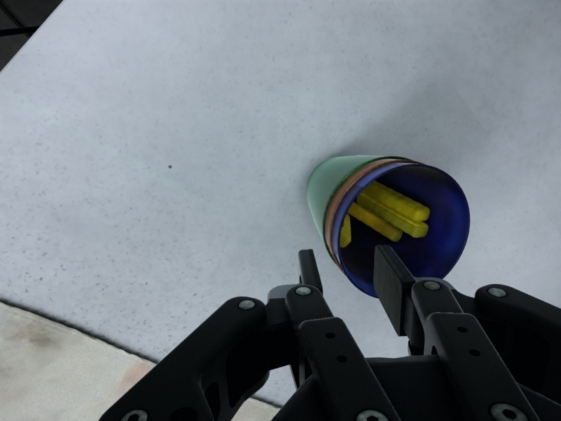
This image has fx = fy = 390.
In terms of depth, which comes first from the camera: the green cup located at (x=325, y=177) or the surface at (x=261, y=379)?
The surface at (x=261, y=379).
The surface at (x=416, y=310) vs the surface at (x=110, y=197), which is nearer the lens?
The surface at (x=416, y=310).
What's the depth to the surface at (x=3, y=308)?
280 mm.
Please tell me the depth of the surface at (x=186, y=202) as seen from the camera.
291 mm.
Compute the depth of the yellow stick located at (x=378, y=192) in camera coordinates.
266 mm.
